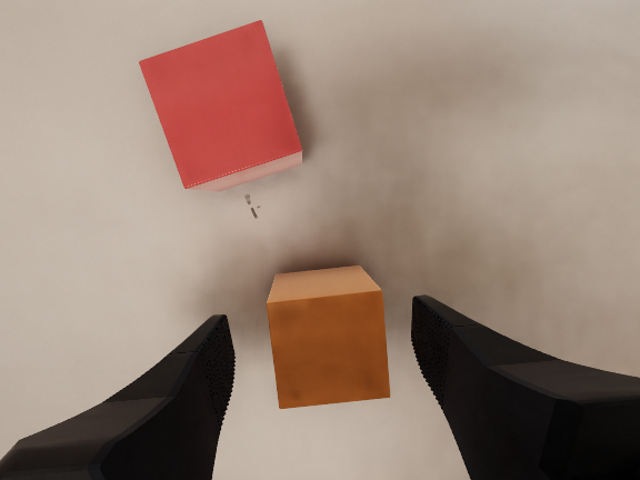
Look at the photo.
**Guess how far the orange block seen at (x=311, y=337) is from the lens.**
approximately 103 mm

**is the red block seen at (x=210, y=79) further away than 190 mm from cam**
no

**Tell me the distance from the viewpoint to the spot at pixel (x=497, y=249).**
approximately 145 mm

